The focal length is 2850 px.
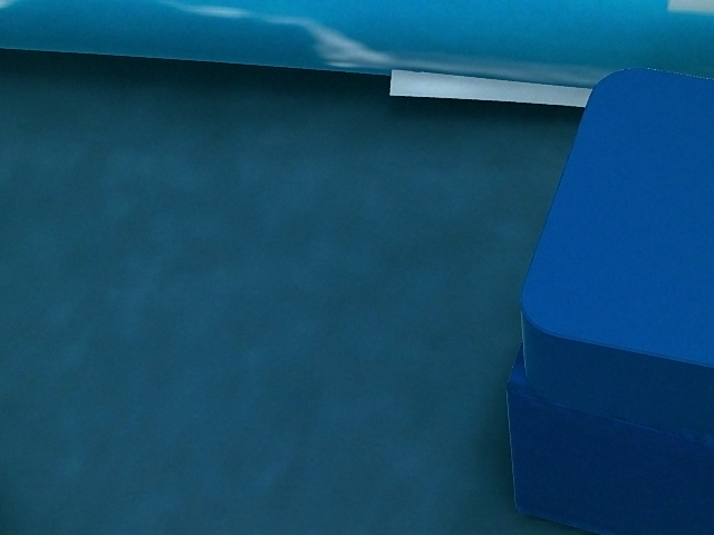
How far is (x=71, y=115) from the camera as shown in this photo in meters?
0.582

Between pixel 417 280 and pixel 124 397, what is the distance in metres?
0.061

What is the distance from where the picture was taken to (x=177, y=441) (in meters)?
0.529

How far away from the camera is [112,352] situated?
0.543 metres

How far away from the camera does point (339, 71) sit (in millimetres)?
583

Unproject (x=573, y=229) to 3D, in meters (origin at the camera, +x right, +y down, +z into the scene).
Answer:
(0.036, -0.006, 0.478)

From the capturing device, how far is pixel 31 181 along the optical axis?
57.2cm

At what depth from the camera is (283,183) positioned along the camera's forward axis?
0.566m

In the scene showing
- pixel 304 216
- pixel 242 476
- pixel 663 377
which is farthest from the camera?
pixel 304 216

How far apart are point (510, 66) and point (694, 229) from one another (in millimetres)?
90

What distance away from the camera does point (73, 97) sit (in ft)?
1.920

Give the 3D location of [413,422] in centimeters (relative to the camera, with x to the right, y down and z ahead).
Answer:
(1.0, 2.9, 52.7)

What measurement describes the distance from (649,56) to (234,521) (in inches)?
4.73

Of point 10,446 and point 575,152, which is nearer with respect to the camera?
point 575,152

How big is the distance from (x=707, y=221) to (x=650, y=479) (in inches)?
1.81

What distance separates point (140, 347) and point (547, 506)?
0.088m

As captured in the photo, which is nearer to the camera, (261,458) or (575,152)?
(575,152)

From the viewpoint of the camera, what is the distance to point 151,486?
0.523 metres

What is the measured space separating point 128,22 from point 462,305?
0.287 feet

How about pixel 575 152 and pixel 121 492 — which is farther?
pixel 121 492

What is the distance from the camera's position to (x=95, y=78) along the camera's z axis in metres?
0.588

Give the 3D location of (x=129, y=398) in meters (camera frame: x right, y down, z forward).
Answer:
(-0.043, 0.025, 0.536)

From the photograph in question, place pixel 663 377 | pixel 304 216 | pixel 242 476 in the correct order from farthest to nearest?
pixel 304 216 → pixel 242 476 → pixel 663 377
